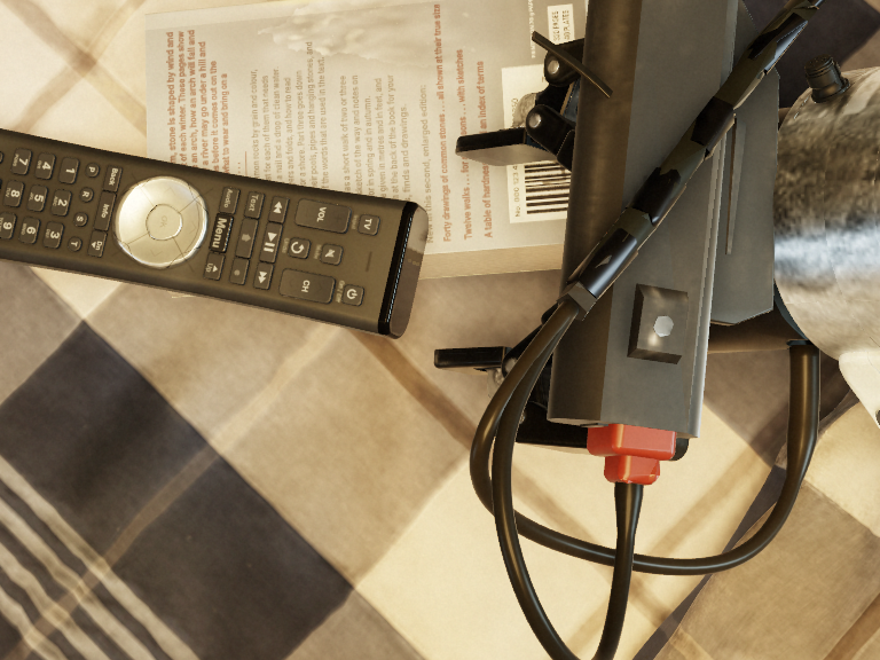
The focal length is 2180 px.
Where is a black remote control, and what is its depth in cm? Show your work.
Position in the image: (170, 235)
Endpoints: (194, 295), (216, 171)
Span in the image = √((216 - 194)² + (295 - 171)²) = 126 px
True span ≈ 4.7 cm
Distance = focal length · true span / span in the image = 2180 · 4.7 / 126 = 81.3 cm
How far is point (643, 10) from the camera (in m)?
0.593
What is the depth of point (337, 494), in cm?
84.2
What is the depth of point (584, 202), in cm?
59.1
